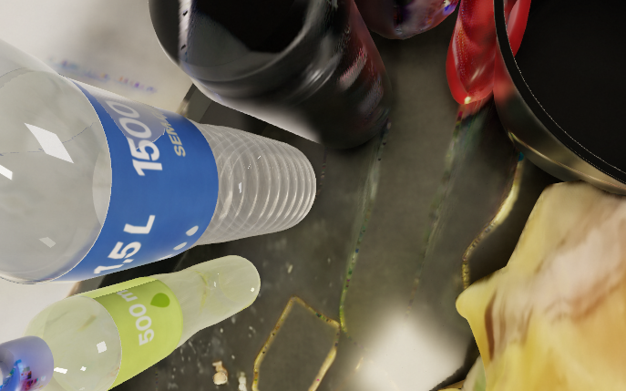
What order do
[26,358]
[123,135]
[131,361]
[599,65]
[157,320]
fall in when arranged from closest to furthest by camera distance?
1. [123,135]
2. [26,358]
3. [131,361]
4. [157,320]
5. [599,65]

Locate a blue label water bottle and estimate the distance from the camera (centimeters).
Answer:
(52, 217), 12.9 centimeters

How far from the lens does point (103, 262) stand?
15.4 cm

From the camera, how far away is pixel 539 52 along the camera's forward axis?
30.5 cm

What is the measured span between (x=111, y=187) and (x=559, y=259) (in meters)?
0.244

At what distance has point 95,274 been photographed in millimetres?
160

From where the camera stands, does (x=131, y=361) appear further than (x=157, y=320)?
No

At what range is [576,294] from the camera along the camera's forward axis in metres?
0.206

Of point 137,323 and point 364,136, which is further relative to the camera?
point 364,136

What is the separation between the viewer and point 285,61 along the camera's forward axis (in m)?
0.163

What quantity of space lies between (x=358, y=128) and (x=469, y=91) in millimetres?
90

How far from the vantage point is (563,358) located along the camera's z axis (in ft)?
0.655

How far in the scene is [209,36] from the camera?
16.1 centimetres

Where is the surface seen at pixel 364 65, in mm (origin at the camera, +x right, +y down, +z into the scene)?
(33, -82, 232)

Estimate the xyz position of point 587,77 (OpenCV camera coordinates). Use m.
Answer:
(0.221, -0.096, 0.293)

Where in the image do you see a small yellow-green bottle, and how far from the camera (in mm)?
(153, 318), 246 mm

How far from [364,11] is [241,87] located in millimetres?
183

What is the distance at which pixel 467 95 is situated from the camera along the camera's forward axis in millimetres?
287

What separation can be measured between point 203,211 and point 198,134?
1.68 inches
